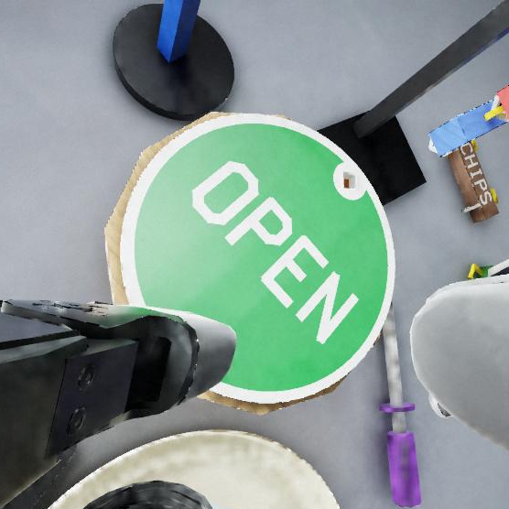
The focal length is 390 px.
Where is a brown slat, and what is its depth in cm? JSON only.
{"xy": [465, 159], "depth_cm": 35.3}
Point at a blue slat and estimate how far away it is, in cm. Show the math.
Position in the image: (449, 138)
Edge pixels: (459, 115), (472, 140)
Apparent size = √((472 − 459)² + (140 − 115)²) = 28 px
Real size ≈ 1.4 cm
Depth = focal length × real size ÷ apparent size = 390 × 1.4 ÷ 28 = 19.5 cm
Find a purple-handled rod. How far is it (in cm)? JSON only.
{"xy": [405, 493], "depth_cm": 26.7}
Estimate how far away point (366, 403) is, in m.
0.291
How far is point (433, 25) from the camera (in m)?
0.381
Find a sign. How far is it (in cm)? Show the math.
Position in the image: (229, 231)
Edge pixels: (162, 147), (360, 360)
Apparent size = √((360 − 162)² + (360 − 147)²) = 291 px
Real size ≈ 13.7 cm
Depth = focal length × real size ÷ apparent size = 390 × 13.7 ÷ 291 = 18.4 cm
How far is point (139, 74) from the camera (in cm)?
24.3
